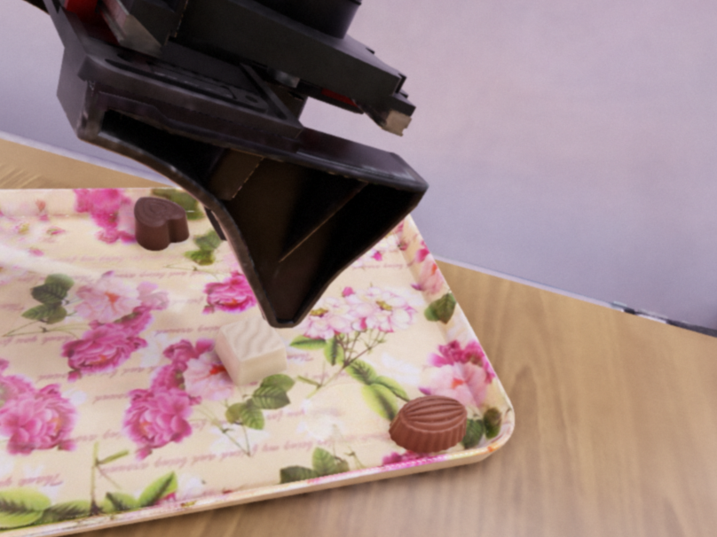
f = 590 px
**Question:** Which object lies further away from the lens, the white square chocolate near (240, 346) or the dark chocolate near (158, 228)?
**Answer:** The dark chocolate

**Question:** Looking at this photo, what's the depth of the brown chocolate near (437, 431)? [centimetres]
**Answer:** 25.7 cm

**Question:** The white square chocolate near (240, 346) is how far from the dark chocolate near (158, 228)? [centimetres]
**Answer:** 10.2 cm

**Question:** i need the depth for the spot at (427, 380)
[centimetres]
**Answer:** 29.7 cm

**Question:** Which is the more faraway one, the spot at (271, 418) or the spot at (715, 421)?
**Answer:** The spot at (715, 421)

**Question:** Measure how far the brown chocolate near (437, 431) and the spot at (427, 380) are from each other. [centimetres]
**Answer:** 4.2 cm

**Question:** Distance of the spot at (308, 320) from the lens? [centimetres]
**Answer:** 31.8 cm

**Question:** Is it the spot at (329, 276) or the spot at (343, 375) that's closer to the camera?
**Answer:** The spot at (329, 276)

